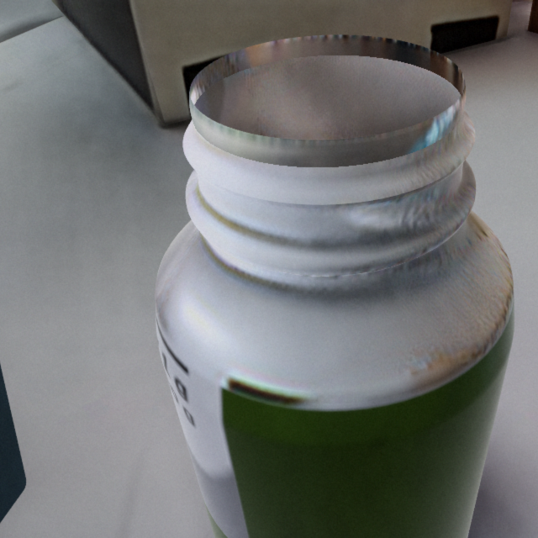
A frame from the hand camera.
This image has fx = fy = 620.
> sideways offset pixel x=430, y=7 vs gripper
(A) 1.9in to the right
(B) 1.9in to the left
A
> How far left/right must the TCP travel to sit in line with pixel x=481, y=222? [inches]
0.7in to the right
> How far should the fingers shift up or down, in the wrist frame, to be in line with pixel x=430, y=7?
(A) 2.2in up
(B) 2.2in down
A
